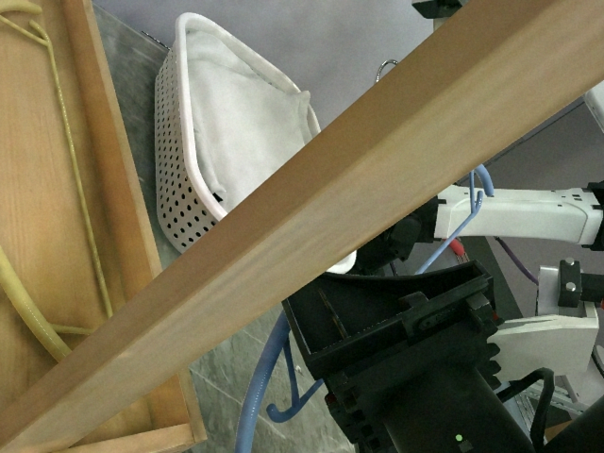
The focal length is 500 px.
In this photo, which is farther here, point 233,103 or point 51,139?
point 233,103

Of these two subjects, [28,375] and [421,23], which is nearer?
[28,375]

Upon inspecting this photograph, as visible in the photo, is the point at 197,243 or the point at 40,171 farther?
the point at 40,171

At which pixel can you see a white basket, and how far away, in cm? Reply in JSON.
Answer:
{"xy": [214, 211], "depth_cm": 43.0}

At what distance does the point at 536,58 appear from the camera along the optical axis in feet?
0.367

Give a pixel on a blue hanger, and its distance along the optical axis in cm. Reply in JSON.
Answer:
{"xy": [273, 352], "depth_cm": 29.4}

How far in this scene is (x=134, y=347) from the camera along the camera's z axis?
180 mm

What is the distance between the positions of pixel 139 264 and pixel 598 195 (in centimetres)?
56.8

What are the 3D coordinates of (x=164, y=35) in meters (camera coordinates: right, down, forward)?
(-0.197, -0.274, 0.712)

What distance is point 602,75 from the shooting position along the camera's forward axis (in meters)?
0.130

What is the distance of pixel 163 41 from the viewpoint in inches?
28.27

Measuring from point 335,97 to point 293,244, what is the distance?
29.62 inches

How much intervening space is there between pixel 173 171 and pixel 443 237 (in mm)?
357

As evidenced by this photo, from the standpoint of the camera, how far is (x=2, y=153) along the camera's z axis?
404 mm

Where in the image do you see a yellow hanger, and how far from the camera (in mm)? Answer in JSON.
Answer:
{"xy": [23, 305], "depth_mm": 324}

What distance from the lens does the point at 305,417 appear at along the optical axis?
0.503 metres

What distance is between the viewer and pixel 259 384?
0.288 m

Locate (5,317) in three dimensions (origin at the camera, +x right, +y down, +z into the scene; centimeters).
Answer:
(-20.1, 6.2, 33.6)

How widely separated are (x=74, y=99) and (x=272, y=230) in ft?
1.449

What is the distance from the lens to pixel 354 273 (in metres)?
0.691
